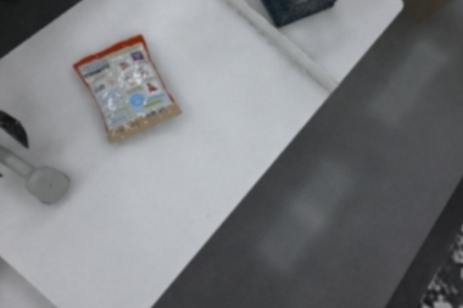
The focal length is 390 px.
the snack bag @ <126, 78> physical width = 0.148m
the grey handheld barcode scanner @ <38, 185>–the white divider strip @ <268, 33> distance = 0.647m
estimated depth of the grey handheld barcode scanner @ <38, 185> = 0.744m
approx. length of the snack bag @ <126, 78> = 0.215m
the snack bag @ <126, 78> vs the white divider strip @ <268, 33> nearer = The snack bag
